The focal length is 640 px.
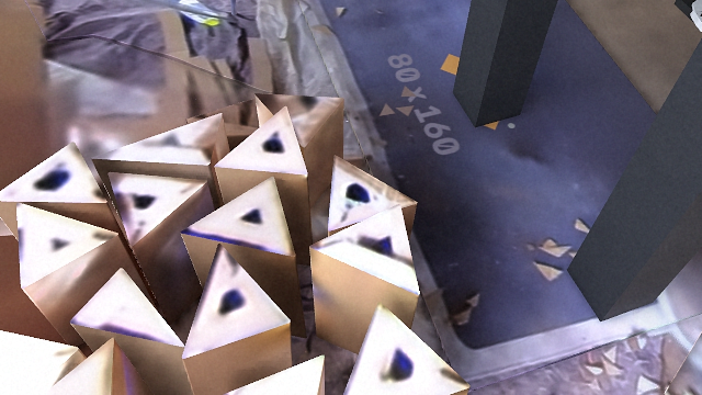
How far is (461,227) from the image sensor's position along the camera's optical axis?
61.27 inches

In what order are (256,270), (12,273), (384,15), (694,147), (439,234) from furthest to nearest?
(384,15)
(439,234)
(12,273)
(256,270)
(694,147)

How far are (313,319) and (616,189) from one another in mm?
687

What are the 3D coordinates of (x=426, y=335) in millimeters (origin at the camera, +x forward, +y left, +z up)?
(1402, -165, -302)

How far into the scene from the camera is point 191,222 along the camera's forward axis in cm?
126.1

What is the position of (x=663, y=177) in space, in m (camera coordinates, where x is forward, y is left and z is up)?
(1.097, -0.535, 0.035)

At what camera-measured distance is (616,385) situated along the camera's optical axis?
1345 millimetres

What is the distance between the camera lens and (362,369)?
0.96 metres

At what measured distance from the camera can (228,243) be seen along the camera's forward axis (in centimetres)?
113.1

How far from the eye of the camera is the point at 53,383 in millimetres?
921

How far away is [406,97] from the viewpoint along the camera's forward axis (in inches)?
71.17

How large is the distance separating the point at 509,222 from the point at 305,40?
0.85m

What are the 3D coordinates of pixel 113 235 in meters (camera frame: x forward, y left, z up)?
(1.077, 0.400, -0.064)

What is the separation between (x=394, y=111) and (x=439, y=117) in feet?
0.41

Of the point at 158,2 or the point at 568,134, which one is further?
the point at 158,2

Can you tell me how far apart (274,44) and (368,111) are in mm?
396

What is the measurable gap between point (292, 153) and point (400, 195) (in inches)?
8.97

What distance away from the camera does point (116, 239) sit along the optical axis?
1.08 m

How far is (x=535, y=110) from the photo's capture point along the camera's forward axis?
178.8cm

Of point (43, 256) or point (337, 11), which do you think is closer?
point (43, 256)

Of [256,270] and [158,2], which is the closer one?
[256,270]

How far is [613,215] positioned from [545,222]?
1.028ft

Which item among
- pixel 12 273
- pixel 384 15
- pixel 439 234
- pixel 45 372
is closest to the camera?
pixel 45 372
